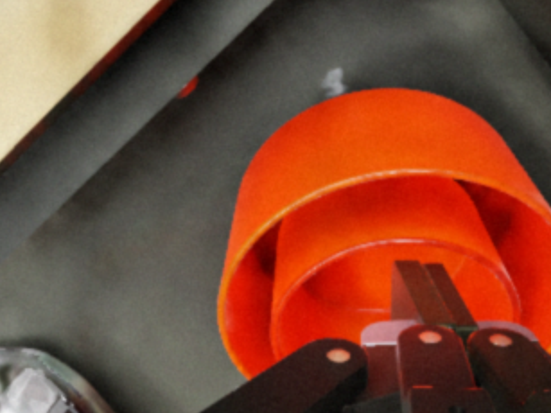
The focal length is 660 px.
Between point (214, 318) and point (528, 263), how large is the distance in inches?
4.06

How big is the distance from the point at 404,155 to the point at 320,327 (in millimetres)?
80

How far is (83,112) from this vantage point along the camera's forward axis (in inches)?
5.49

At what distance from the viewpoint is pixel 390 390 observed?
11.6 centimetres

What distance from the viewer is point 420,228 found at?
155mm

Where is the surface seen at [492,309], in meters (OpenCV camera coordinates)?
(0.060, 0.029, 0.183)

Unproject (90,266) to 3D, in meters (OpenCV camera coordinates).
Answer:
(-0.061, 0.020, 0.220)

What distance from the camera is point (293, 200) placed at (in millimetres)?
144

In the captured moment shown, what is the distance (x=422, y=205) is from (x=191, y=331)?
0.330 ft

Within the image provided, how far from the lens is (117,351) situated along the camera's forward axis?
9.04 inches

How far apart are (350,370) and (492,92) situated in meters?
0.124

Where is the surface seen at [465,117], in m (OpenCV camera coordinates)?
(0.048, -0.023, 0.168)

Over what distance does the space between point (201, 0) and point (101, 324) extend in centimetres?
13.1

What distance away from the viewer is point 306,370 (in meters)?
0.112

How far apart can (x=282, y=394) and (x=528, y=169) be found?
0.456ft

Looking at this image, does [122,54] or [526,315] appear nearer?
[122,54]

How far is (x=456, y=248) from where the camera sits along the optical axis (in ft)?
0.503

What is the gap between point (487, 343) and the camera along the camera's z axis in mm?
122

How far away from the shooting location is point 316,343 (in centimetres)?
12.0
